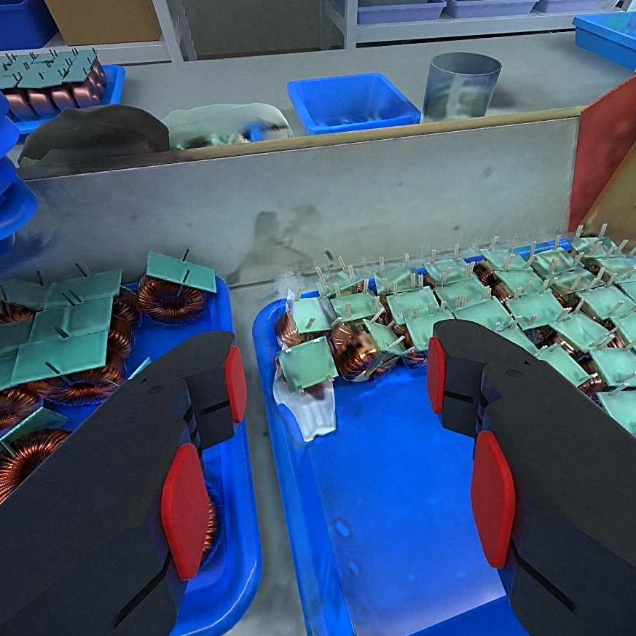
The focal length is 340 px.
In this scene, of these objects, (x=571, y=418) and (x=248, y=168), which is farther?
(x=248, y=168)

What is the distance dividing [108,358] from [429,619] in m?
0.245

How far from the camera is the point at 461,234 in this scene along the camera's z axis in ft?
1.084

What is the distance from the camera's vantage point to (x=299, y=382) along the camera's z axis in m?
0.219

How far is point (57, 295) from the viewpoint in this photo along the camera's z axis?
24.8 centimetres

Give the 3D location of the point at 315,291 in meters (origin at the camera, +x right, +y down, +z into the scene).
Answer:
(-0.001, -0.021, 0.280)

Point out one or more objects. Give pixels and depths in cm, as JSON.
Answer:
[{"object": "choke", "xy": [446, 266], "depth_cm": 26.7}, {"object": "inductor", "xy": [68, 365], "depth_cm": 21.1}]

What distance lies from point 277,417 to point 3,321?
21.5 cm

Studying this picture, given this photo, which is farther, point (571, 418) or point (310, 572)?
point (310, 572)

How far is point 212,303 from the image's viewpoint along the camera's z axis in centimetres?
29.3

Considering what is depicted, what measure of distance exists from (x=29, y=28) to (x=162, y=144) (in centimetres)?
150.2

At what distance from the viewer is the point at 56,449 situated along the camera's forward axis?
100mm

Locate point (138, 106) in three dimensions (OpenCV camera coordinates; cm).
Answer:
(-30.2, -35.5, 59.4)

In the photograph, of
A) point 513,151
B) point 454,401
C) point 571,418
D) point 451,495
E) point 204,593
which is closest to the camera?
point 571,418

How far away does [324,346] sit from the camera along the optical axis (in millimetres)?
222

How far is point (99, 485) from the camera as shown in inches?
3.34

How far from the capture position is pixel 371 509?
0.654 ft

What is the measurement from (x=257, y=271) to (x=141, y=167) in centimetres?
11.9
